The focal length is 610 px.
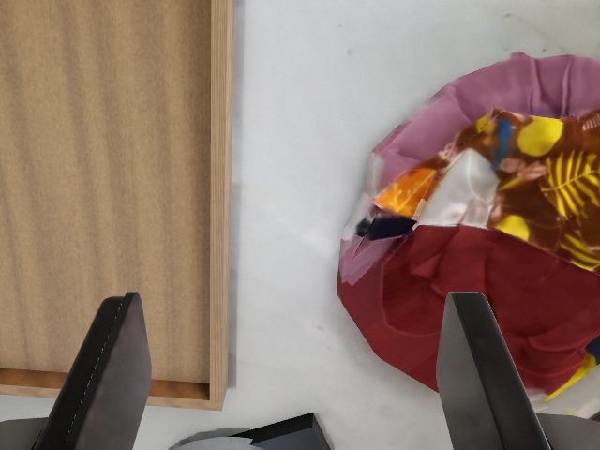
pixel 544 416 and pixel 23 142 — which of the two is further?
pixel 23 142

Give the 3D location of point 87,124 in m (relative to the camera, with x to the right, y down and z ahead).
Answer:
(-0.119, -0.057, 0.342)

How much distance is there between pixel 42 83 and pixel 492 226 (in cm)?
26.5

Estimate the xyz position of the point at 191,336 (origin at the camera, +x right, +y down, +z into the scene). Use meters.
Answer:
(-0.070, 0.072, 0.396)

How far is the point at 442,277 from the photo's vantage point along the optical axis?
1.193ft

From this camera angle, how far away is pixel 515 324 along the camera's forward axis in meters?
0.38

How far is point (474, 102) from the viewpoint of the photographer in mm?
332

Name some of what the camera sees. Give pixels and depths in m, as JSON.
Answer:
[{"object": "wooden tray wall", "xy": [217, 342], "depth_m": 0.377}]

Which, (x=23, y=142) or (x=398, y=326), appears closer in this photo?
(x=23, y=142)

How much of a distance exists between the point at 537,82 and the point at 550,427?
28.4 cm

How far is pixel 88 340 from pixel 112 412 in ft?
0.04

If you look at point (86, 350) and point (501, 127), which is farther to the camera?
point (501, 127)

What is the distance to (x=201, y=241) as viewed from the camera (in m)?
0.37

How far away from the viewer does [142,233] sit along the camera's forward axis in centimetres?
36.8

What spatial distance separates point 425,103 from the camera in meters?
0.34

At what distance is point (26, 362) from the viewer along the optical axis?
16.10 inches

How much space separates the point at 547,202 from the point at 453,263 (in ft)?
0.21

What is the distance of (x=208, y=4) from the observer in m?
0.32
